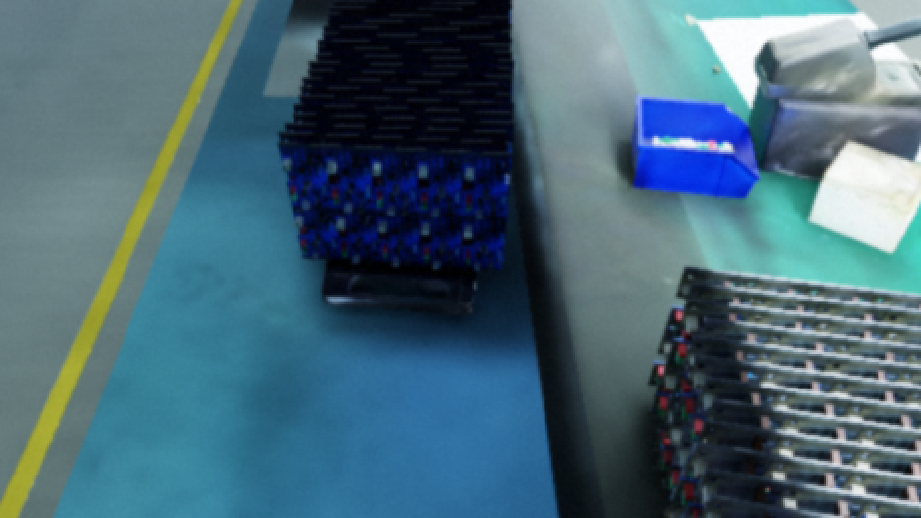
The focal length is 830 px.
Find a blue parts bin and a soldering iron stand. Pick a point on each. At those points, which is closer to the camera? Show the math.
Blue parts bin: pixel (690, 123), depth ≈ 98.5 cm
Soldering iron stand: pixel (781, 70), depth ≈ 89.2 cm
Depths: 89.2 < 98.5
Closer to the camera: soldering iron stand
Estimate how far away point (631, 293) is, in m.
0.804
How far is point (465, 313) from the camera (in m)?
0.779
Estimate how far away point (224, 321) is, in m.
0.800
